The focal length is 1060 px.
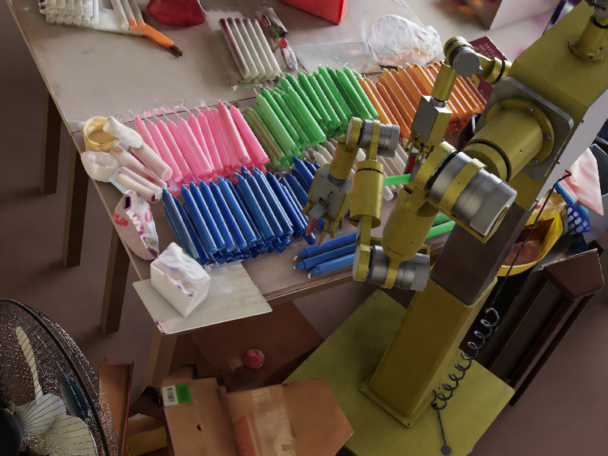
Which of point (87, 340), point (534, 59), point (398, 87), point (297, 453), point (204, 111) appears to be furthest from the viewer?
point (87, 340)

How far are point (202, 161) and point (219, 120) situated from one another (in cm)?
16.9

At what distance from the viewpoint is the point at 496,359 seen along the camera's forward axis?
321.0cm

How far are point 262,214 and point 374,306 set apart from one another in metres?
0.717

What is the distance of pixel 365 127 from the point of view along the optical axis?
2233 millimetres

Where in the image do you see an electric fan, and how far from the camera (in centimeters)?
(49, 433), 193.6 centimeters

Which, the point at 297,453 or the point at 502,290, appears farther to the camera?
the point at 502,290

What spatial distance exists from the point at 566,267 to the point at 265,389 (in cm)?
95.5

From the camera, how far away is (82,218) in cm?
317.0

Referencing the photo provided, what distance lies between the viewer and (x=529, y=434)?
331.0 centimetres

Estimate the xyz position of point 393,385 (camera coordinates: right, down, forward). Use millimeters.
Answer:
(240, 420, 2842)

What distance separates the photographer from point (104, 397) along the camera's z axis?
2320 mm

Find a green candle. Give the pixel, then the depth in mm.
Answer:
(317, 89), 2903 mm

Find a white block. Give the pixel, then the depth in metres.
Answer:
(186, 280), 2.366 metres

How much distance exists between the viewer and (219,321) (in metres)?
2.409

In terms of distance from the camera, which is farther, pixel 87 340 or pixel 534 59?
pixel 87 340

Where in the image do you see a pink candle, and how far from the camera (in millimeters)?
[234,112], 2774 millimeters

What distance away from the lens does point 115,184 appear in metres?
2.580

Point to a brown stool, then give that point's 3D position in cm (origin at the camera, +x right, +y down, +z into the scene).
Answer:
[586, 273], at (77.2, 12.5, 290.9)

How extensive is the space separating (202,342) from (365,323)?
484 millimetres

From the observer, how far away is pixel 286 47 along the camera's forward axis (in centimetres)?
306.6

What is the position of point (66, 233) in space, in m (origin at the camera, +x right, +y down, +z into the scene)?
(-0.718, 0.016, 3.221)
